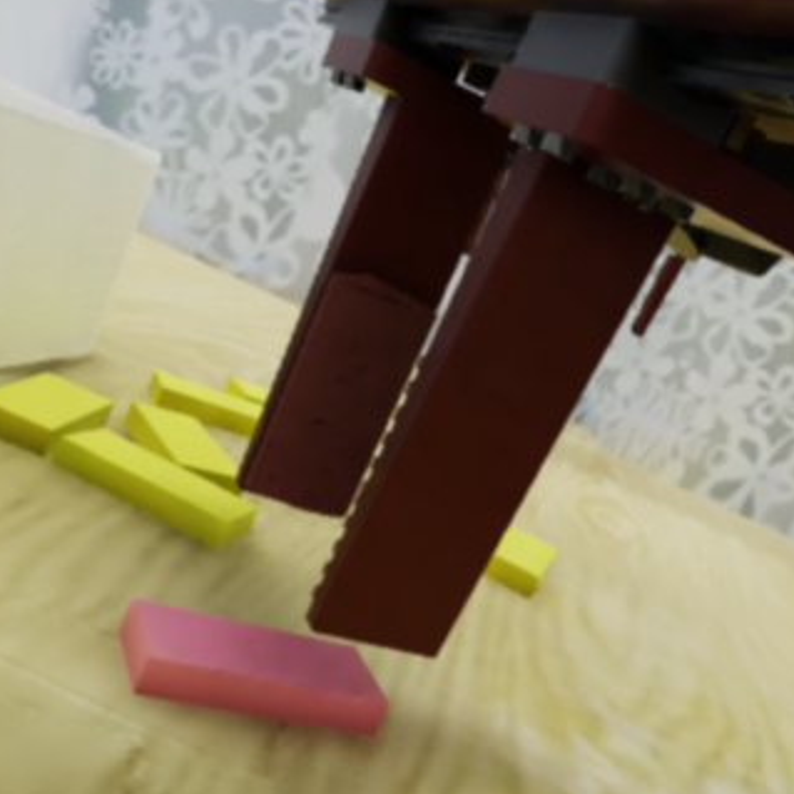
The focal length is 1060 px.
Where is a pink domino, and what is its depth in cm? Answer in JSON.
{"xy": [165, 643], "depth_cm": 17.4}
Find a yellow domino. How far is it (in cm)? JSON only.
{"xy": [8, 406], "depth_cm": 24.9}
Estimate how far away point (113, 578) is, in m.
0.206
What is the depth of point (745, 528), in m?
0.642
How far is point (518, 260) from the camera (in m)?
0.136
